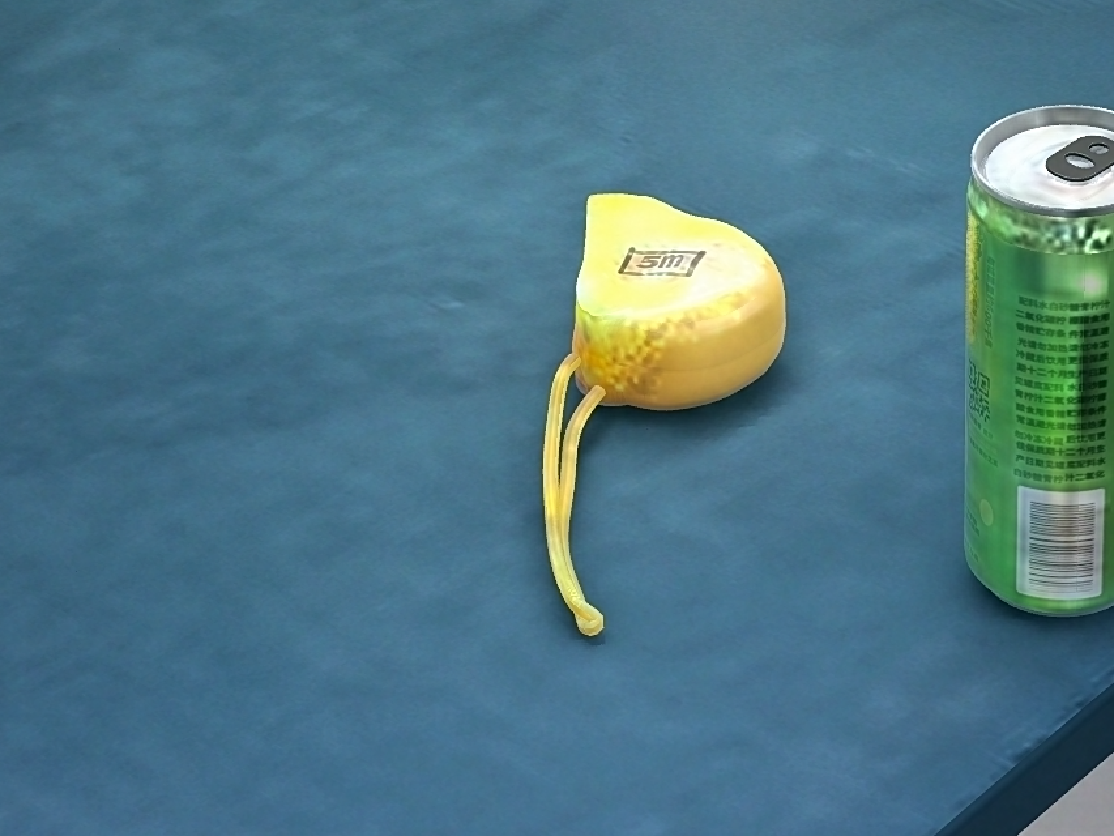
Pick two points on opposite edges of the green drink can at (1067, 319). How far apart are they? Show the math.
Actual span: about 15.3 cm
Endpoints: (1065, 616), (1069, 105)
Span in the image = sqrt((1069 - 1065)^2 + (616 - 105)^2) = 511 px
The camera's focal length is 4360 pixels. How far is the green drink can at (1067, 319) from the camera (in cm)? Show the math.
Depth = focal length * actual span / span in the image = 4360 * 15.3 / 511 = 130.5 cm
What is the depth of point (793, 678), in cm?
128.3
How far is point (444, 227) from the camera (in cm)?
148.6
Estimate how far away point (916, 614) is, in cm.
130.5
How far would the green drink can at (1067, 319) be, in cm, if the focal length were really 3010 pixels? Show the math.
Depth = focal length * actual span / span in the image = 3010 * 15.3 / 511 = 90.1 cm
